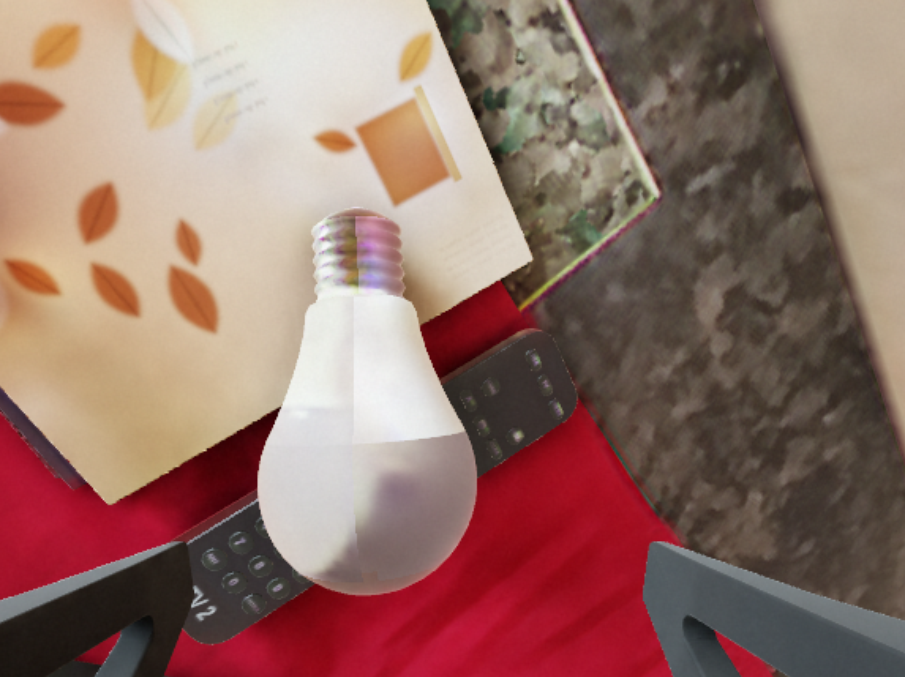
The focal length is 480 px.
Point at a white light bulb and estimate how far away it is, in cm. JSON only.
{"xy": [354, 466], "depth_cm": 10.7}
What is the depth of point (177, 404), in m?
0.151
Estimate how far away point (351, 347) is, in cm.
12.0
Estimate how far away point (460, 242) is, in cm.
16.1
